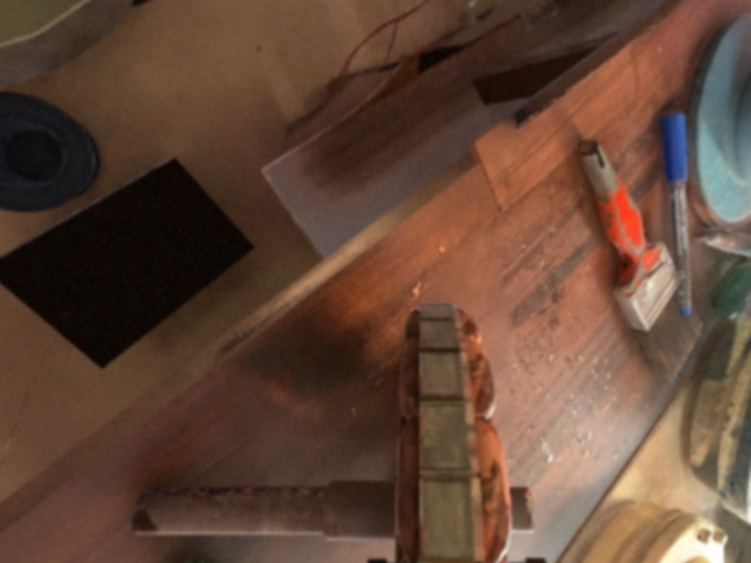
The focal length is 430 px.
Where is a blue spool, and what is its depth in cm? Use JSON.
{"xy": [6, 128], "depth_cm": 58.8}
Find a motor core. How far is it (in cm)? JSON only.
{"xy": [430, 510], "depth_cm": 8.0}
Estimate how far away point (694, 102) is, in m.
0.286
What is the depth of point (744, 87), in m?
0.297
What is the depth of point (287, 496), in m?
0.133
